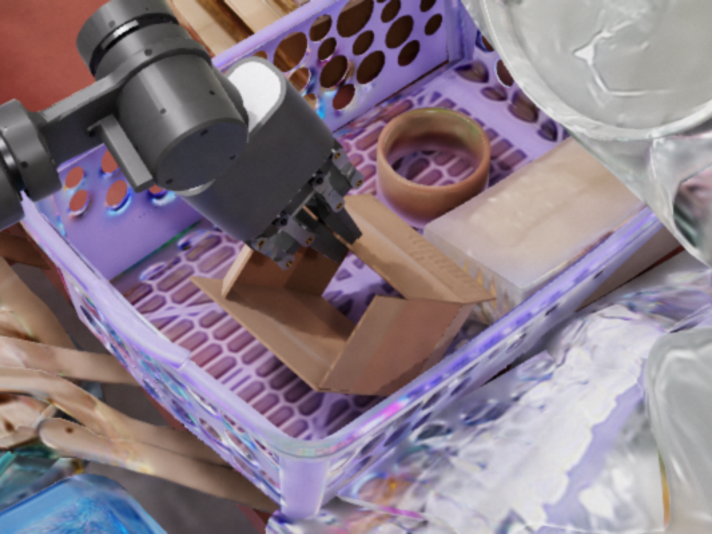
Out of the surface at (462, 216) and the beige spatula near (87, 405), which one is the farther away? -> The beige spatula near (87, 405) is farther.
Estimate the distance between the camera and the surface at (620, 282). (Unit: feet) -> Its depth is about 6.6 feet.
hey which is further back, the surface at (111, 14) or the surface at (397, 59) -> Farther: the surface at (397, 59)
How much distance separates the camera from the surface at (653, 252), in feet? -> About 6.7 feet from the camera.
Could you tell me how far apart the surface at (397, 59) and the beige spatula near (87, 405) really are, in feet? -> ~1.4 feet
